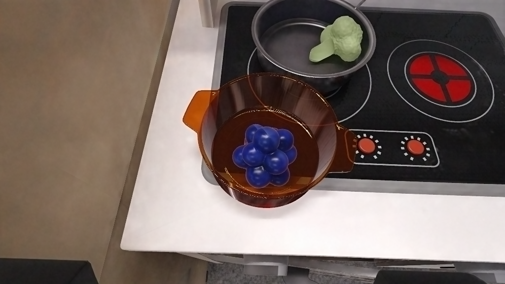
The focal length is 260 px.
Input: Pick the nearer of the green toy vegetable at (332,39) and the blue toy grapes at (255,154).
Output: the blue toy grapes
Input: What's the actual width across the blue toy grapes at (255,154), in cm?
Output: about 4.1 cm
